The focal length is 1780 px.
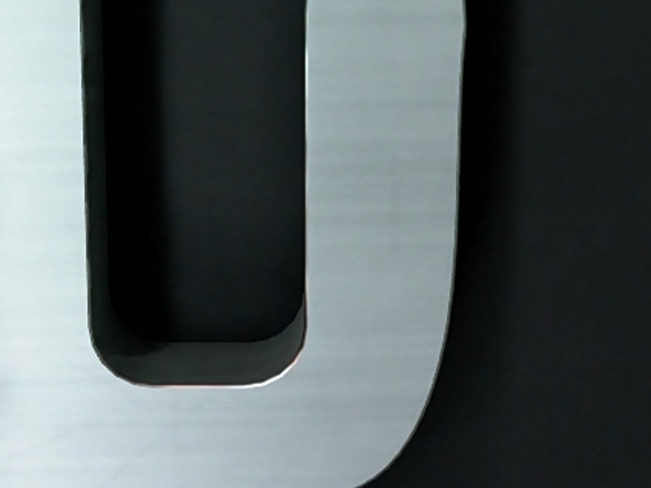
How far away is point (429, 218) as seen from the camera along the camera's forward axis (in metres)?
0.231

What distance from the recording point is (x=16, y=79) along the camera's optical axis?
22.7cm

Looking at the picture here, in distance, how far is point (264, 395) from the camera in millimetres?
237

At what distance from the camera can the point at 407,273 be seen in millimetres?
233

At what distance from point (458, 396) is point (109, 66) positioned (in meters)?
0.069

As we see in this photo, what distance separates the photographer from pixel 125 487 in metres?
0.239

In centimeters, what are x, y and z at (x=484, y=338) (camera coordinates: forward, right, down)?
(25.7, 2.3, 1.4)

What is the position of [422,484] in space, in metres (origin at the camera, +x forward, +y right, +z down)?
(0.262, 0.014, 0.035)

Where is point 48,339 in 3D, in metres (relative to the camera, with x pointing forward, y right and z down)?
(0.235, -0.037, 0.013)

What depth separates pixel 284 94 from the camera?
9.79 inches

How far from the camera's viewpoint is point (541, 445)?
26.0 centimetres

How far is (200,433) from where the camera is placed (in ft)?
0.780

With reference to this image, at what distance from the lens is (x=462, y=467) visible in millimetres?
261
